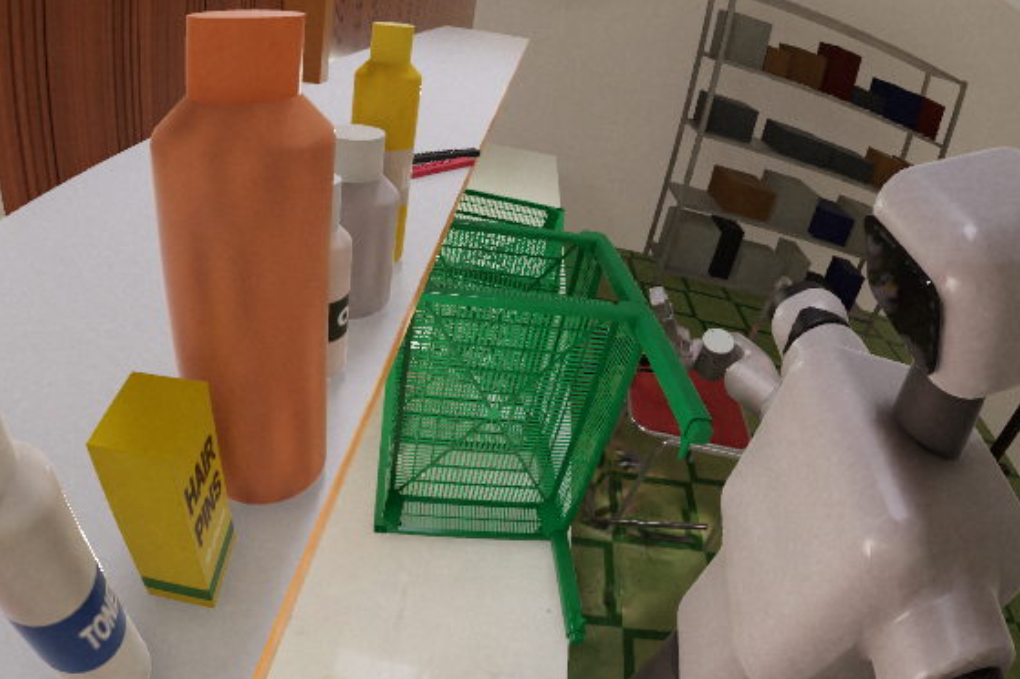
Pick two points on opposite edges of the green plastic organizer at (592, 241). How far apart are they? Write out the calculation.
True span ≈ 46.0 cm
Opposite edges: (446, 536), (568, 232)
Apparent span = √((568 - 446)² + (536 - 232)²) = 328 px
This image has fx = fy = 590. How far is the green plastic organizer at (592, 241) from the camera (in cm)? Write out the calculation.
Depth = focal length × true span / apparent span = 590 × 46.0 / 328 = 82.7 cm
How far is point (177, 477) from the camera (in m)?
0.122
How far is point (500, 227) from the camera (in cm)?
74.7
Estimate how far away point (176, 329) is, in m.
0.153
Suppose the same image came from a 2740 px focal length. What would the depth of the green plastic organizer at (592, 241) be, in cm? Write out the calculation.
Depth = focal length × true span / apparent span = 2740 × 46.0 / 328 = 384.3 cm
